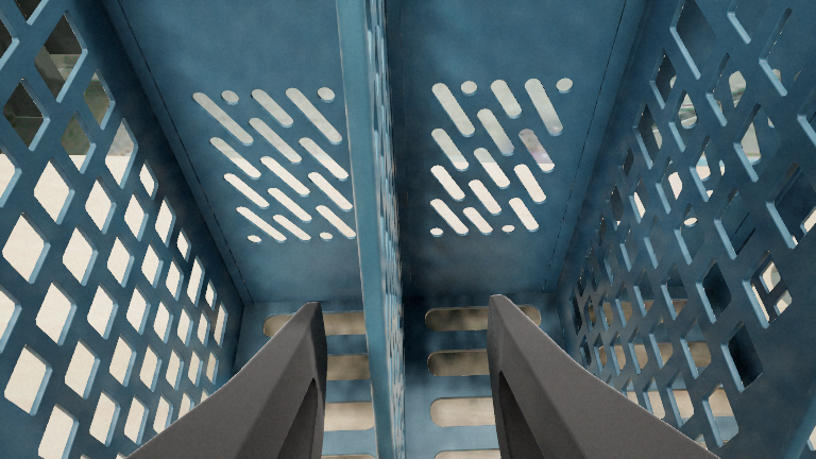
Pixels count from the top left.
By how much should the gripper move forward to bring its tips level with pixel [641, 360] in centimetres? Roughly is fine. 11 cm
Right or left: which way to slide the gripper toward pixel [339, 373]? Left
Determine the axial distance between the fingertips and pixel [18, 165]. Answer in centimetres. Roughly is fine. 3 cm
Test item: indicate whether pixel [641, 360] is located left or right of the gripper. Right
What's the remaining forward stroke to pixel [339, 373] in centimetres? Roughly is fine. 11 cm
